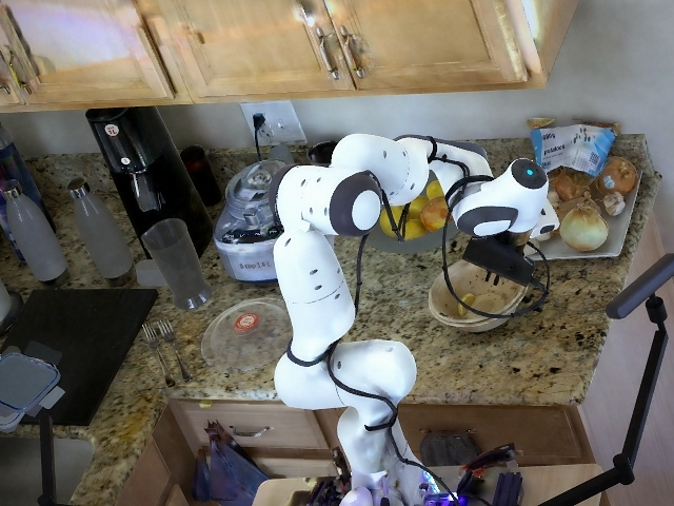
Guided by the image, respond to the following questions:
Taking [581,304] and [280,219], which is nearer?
[280,219]

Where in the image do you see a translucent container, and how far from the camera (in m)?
(16,394), 4.910 m

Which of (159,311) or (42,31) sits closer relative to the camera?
(42,31)

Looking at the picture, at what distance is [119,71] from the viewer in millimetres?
4695

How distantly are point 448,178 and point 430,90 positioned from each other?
12.25 inches

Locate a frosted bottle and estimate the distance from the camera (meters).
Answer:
[36, 255], 5.126 meters

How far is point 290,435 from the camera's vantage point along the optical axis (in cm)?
481.3

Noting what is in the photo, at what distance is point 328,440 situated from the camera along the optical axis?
4.809 metres

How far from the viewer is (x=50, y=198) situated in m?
5.474

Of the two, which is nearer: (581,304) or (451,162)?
(451,162)

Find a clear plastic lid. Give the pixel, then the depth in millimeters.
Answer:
(270,324), 4813 millimeters

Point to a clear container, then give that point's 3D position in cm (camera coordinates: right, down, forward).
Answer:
(179, 246), at (-33.1, -1.4, 488.8)

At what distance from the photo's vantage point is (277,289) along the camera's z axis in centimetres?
495.3

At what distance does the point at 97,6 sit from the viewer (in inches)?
180.78

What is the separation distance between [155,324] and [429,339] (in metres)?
0.655

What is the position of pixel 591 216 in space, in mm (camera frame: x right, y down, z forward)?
(511, -73, 4670)

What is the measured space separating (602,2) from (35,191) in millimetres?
1433

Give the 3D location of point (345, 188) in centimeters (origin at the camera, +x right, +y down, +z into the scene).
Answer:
(1.5, -10.8, 386.7)

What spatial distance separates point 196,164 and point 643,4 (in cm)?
113.4

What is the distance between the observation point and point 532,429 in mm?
4558

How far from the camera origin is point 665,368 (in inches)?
197.50
